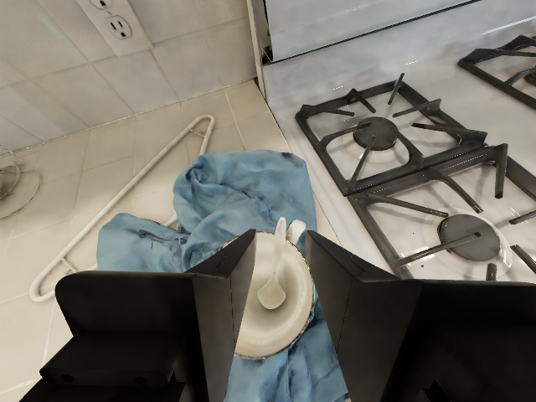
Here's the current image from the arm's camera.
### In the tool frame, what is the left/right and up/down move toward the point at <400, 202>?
0.175 m to the right; 0.024 m down

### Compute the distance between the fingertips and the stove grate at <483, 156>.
0.398 m

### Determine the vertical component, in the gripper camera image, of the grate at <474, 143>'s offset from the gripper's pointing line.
0.053 m up

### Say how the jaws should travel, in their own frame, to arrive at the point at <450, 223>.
0.256 m to the right; 0.056 m down; 0.143 m forward

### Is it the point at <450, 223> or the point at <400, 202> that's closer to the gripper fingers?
the point at <400, 202>

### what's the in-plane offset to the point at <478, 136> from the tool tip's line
0.333 m to the right; 0.063 m up

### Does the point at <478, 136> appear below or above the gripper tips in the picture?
above

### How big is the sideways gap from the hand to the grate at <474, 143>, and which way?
0.337 m to the right

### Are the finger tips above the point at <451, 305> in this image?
yes

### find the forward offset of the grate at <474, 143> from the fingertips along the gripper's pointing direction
0.224 m

